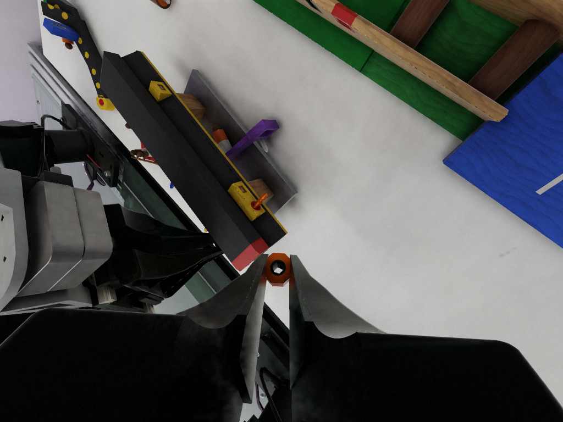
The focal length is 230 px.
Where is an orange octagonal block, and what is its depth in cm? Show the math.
Position in the image: (282, 259)
Edge pixels: (277, 252), (277, 286)
Apparent size = 286 - 252 = 34 px
Actual size ≈ 2.1 cm
Depth = focal length · actual size / apparent size = 230 · 2.1 / 34 = 14.2 cm
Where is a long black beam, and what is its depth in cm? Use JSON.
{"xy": [192, 179], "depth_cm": 21.4}
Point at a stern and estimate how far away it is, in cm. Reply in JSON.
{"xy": [64, 9], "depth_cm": 36.0}
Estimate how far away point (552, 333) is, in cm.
17.7
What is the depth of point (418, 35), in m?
0.147
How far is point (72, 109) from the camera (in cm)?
47.3
